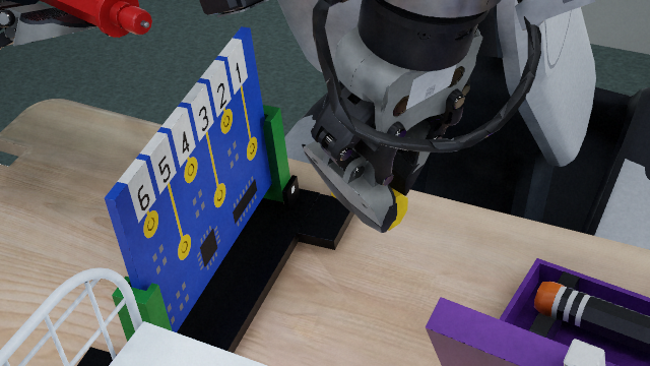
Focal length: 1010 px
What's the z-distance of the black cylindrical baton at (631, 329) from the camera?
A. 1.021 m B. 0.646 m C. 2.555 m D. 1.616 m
B. 0.646 m
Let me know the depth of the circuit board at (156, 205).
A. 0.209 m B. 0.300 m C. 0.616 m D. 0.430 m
C. 0.616 m
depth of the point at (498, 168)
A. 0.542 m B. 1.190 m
B. 1.190 m
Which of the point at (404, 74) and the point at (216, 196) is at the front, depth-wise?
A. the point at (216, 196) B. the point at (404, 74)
B. the point at (404, 74)
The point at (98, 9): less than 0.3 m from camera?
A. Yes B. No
B. No
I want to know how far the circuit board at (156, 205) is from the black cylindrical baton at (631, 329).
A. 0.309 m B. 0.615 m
A. 0.309 m
